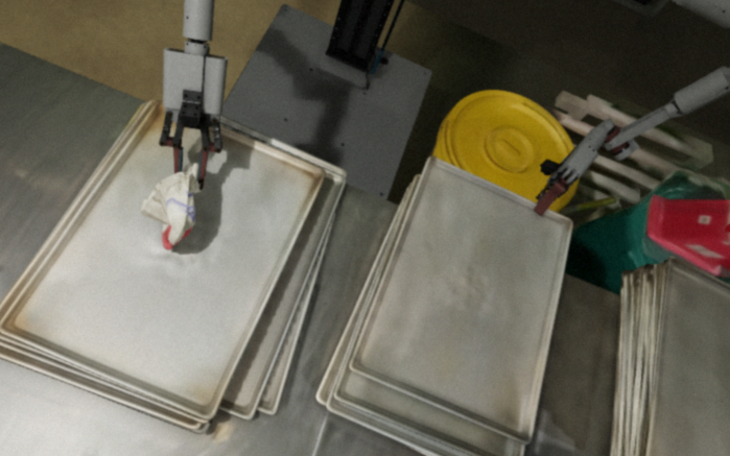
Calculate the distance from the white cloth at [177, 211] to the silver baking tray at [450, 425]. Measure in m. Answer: Roughly 0.549 metres.
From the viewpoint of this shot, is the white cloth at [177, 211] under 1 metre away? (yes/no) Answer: yes
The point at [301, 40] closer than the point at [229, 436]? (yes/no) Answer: no
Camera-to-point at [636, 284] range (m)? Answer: It's about 1.048 metres away.
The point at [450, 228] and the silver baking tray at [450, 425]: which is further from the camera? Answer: The point at [450, 228], it's more distant.
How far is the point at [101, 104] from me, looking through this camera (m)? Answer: About 0.951 metres.
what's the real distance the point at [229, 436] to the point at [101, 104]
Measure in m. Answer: roughly 0.627 metres
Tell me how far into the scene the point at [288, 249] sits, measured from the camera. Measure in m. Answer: It's about 0.870 metres away.
